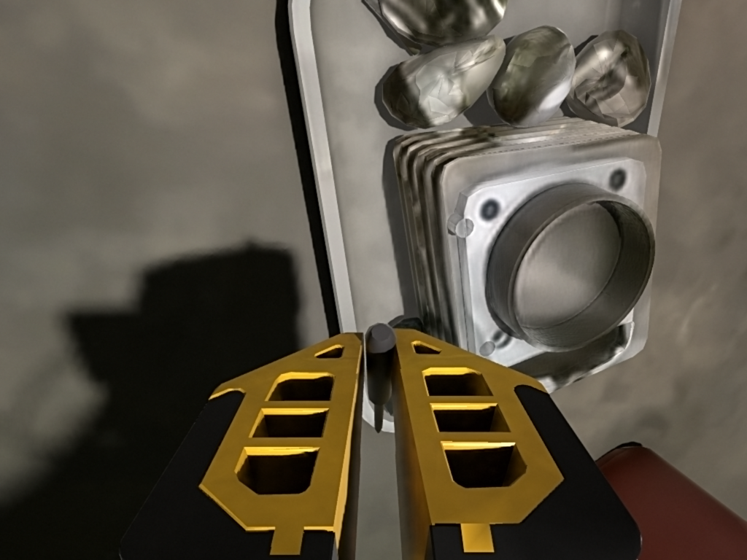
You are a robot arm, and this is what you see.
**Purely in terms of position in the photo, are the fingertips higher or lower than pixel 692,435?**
higher

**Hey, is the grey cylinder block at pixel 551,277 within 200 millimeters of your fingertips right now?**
yes

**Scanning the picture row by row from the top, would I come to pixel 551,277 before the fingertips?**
yes

